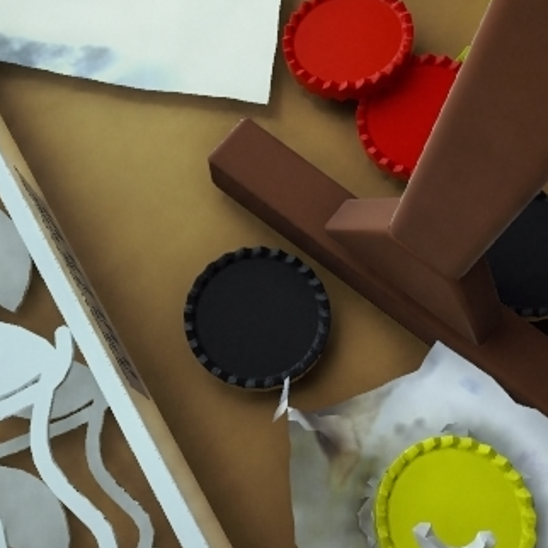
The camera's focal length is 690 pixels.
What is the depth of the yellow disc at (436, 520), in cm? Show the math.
True size ≈ 3.2 cm
Edge pixels: (373, 520), (536, 520)
Apparent size = 536 − 373 = 163 px
Distance = focal length × true size / apparent size = 690 × 3.2 / 163 = 13.5 cm
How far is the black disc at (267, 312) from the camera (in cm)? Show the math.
True size ≈ 3.1 cm
Edge pixels: (192, 350), (323, 285)
Apparent size = √((323 − 192)² + (350 − 285)²) = 146 px
Distance = focal length × true size / apparent size = 690 × 3.1 / 146 = 14.7 cm
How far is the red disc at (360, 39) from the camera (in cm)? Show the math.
True size ≈ 3.1 cm
Edge pixels: (286, 56), (413, 28)
Apparent size = √((413 − 286)² + (56 − 28)²) = 130 px
Distance = focal length × true size / apparent size = 690 × 3.1 / 130 = 16.5 cm
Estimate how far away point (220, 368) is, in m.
0.146
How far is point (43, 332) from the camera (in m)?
0.150
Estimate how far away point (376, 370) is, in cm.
15.4
